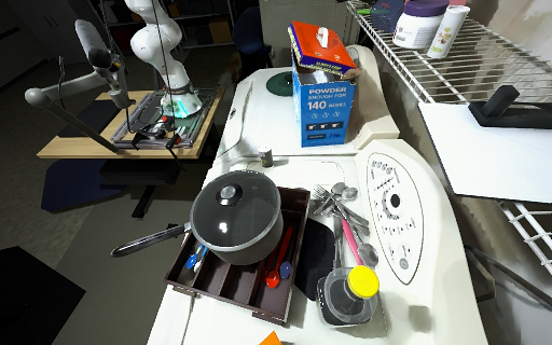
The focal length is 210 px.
How far away does the dark brown tray located at column 262, row 301 sit from the point where this was shot? 0.463 meters.
Estimate the camera's range to the point at column 436, row 197. 0.432 meters.
How do the point at column 47, row 153 and the blue laundry powder box located at column 322, row 116 compare, which is closer to the camera? The blue laundry powder box located at column 322, row 116.
